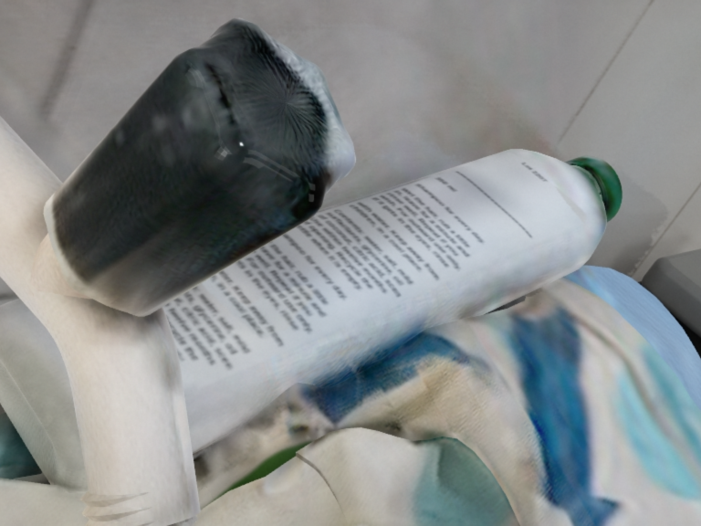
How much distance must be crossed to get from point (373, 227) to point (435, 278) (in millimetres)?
30

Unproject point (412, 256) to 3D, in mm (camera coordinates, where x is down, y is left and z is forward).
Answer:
(-2, -22, 334)

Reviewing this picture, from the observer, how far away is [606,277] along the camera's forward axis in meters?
0.628

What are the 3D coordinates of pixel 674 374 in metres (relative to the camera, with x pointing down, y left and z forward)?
(0.053, -0.152, 0.432)

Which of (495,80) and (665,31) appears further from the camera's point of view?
(665,31)

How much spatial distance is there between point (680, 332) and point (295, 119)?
589mm

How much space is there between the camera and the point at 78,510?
0.253 metres

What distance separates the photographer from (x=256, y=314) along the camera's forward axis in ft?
0.959

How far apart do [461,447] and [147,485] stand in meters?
0.149

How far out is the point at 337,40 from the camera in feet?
1.079

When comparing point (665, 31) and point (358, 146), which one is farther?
point (665, 31)

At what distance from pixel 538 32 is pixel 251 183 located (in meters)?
0.345

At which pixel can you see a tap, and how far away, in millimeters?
(174, 218), 112 millimeters

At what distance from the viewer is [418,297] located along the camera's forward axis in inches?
12.69

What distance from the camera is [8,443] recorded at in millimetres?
279

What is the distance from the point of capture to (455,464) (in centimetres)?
25.9

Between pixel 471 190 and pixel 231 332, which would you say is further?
pixel 471 190

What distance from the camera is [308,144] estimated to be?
0.365 ft
